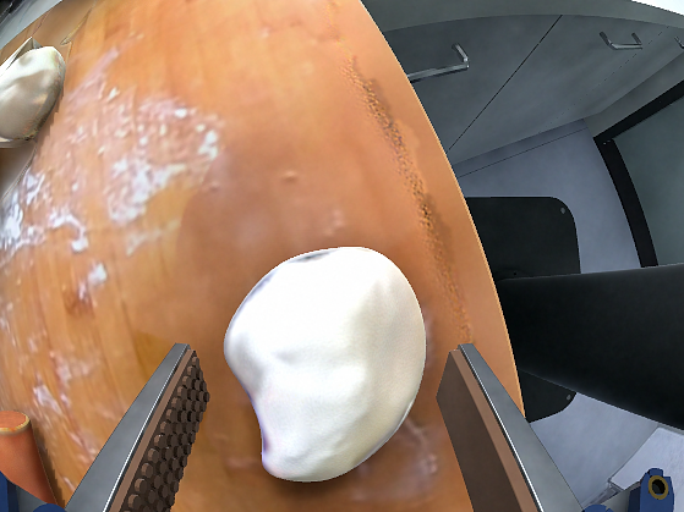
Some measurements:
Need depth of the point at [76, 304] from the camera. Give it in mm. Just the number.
107
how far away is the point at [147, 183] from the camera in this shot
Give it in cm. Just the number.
11.3
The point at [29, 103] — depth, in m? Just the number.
0.094
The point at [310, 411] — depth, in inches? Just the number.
3.0
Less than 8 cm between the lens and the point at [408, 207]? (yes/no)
No.
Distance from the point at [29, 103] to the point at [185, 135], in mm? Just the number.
102
